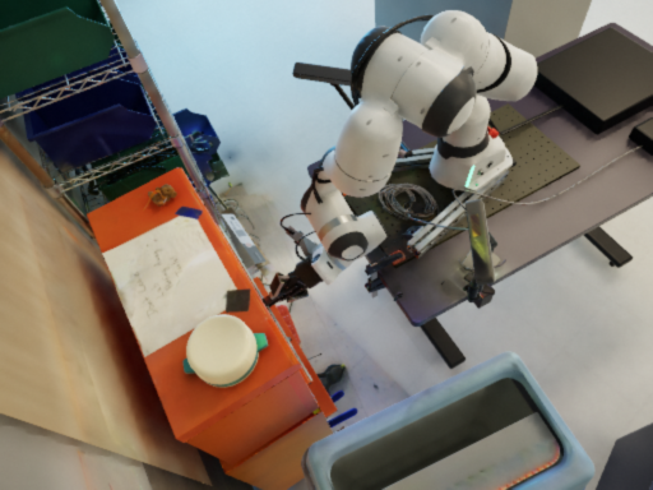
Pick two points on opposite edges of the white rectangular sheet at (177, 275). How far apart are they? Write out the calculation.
Physical span ≈ 21.9 cm
Opposite edges: (121, 300), (219, 257)
Span in the image = √((219 - 121)² + (300 - 257)²) = 107 px
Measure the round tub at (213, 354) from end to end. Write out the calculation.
Physical span ≈ 12.5 cm
Opposite edges: (207, 383), (239, 319)
Span in the image = √((239 - 207)² + (383 - 319)²) = 72 px
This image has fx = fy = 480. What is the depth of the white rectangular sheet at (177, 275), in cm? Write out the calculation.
Distance from the camera = focal length · physical span / span in the image = 480 · 21.9 / 107 = 98.2 cm
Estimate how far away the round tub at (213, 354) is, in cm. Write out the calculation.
Distance from the camera = focal length · physical span / span in the image = 480 · 12.5 / 72 = 83.3 cm
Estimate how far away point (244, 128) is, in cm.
265.5
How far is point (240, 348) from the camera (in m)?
0.851
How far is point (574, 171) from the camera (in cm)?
134.0
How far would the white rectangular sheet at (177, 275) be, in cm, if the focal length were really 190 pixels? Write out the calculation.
Distance from the camera = focal length · physical span / span in the image = 190 · 21.9 / 107 = 38.9 cm
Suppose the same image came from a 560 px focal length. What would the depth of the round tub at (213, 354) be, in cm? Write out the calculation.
Distance from the camera = focal length · physical span / span in the image = 560 · 12.5 / 72 = 97.2 cm
